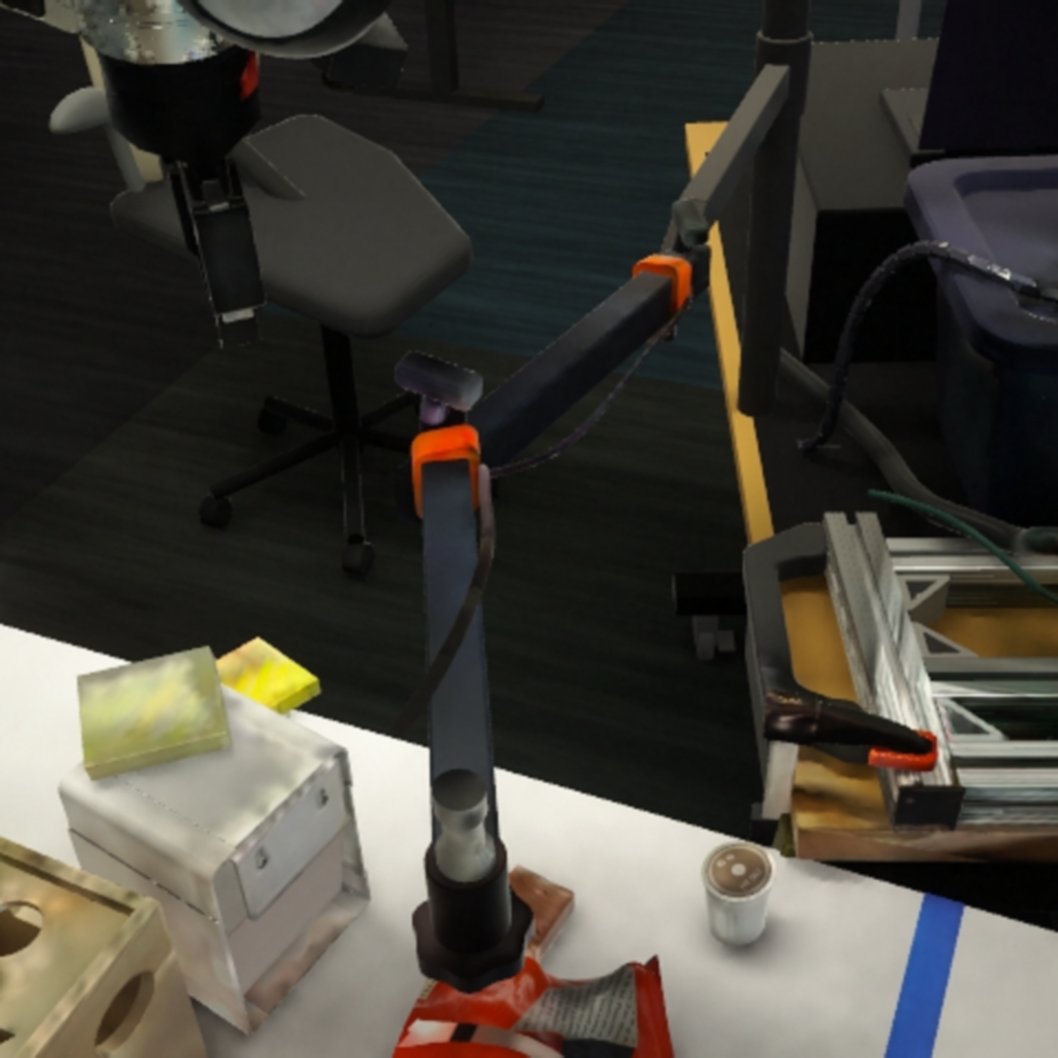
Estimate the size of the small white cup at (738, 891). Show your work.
Real size ≈ 6.2 cm
Endpoints: (738, 840), (738, 945)
Apparent size = 945 − 840 = 105 px
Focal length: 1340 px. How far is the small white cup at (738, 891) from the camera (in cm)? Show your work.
Depth = focal length × real size / apparent size = 1340 × 6.2 / 105 = 79.1 cm
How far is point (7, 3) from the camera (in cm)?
63.5
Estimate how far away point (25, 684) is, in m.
1.028
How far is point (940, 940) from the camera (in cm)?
80.6
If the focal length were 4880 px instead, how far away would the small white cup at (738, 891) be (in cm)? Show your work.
Depth = focal length × real size / apparent size = 4880 × 6.2 / 105 = 288.2 cm
